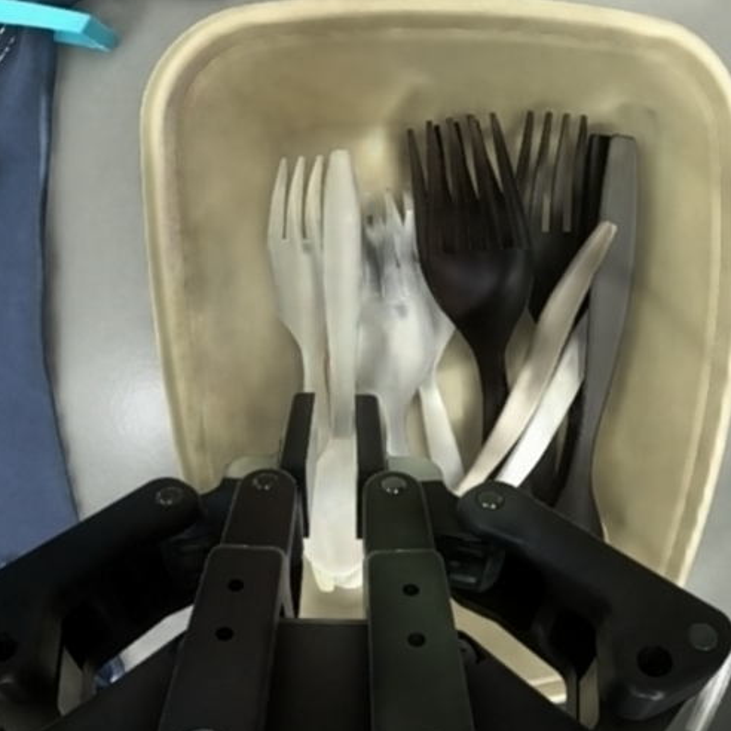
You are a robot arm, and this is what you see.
1. I want the one farther from the camera, the white plastic fork @ [395, 358] or the spot at [159, 538].
white plastic fork @ [395, 358]
2. Estimate the camera's range to the spot at [384, 245]. [cm] Roughly is fine.
14
3. At what distance from the camera does the spot at [394, 60] appear? [cm] Roughly is fine.
10
4. From the camera, how far is the spot at [437, 433]? [cm] Roughly is fine.
16
5. Determine the distance from the spot at [159, 538] to the white plastic fork @ [395, 358]. [cm] Roughly is fine.
9
6. I'd like the distance from the camera to the spot at [632, 352]. [cm] Roughly is fine.
15
